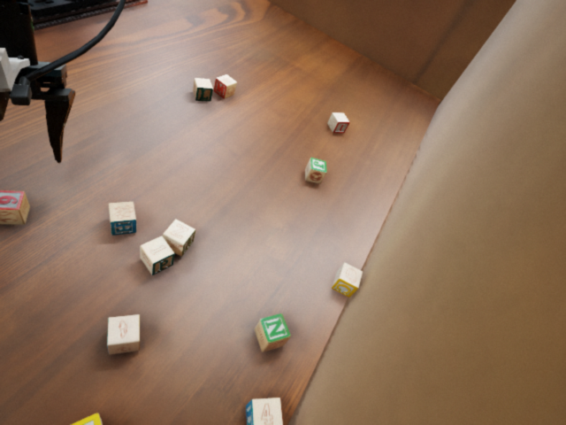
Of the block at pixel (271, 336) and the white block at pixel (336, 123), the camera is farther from the white block.
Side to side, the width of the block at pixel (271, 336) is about 1.5 inches.
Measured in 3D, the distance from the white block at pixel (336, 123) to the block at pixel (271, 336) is 18.9 inches.
